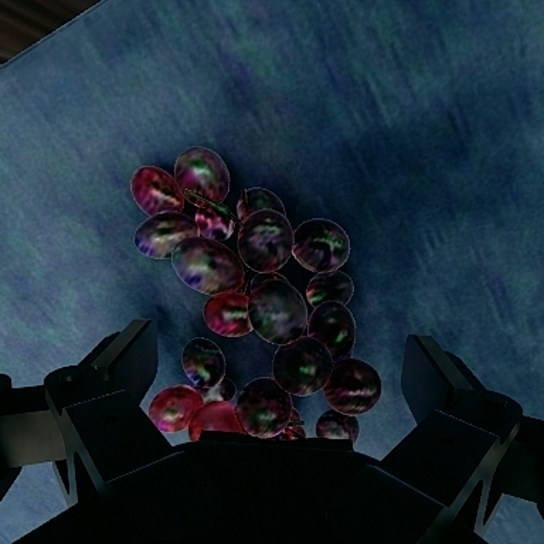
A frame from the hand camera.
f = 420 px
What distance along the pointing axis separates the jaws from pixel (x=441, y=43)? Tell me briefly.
11 mm in the pointing direction.

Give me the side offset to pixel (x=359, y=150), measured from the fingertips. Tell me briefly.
Close to 26 mm to the right.

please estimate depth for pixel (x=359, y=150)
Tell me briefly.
About 145 mm.

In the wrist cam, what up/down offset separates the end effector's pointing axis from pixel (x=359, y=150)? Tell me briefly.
Should be 68 mm up.

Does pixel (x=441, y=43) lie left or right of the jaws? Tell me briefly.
Confirmed: right.

